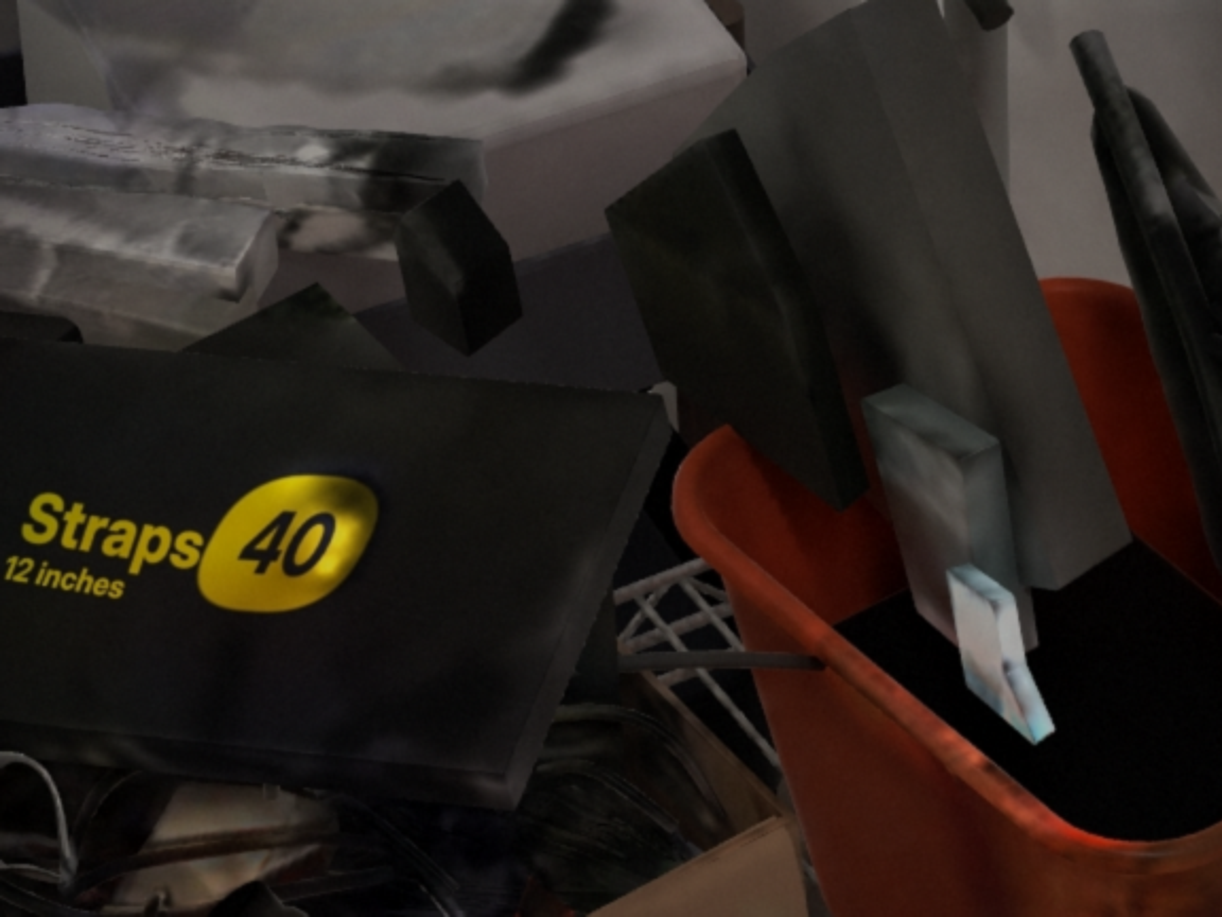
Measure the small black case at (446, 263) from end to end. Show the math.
Real span ≈ 5.6 cm
Opposite edges: (408, 212), (500, 335)
Apparent span = sqrt((500 - 408)^2 + (335 - 212)^2) = 154 px
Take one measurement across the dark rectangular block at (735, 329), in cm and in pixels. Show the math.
Real span ≈ 11.9 cm
Opposite edges: (674, 158), (787, 472)
Apparent span = sqrt((787 - 674)^2 + (472 - 158)^2) = 334 px
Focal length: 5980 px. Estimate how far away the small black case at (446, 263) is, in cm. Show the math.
Distance = focal length * real span / apparent span = 5980 * 5.6 / 154 = 217.5 cm
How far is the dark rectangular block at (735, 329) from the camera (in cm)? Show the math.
Distance = focal length * real span / apparent span = 5980 * 11.9 / 334 = 213.1 cm
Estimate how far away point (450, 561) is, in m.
1.996
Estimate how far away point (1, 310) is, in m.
2.413
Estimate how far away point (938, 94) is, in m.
2.084
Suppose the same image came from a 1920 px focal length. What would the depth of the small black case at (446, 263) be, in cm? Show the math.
Distance = focal length * real span / apparent span = 1920 * 5.6 / 154 = 69.8 cm
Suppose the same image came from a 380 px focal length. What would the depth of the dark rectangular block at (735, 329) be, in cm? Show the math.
Distance = focal length * real span / apparent span = 380 * 11.9 / 334 = 13.5 cm
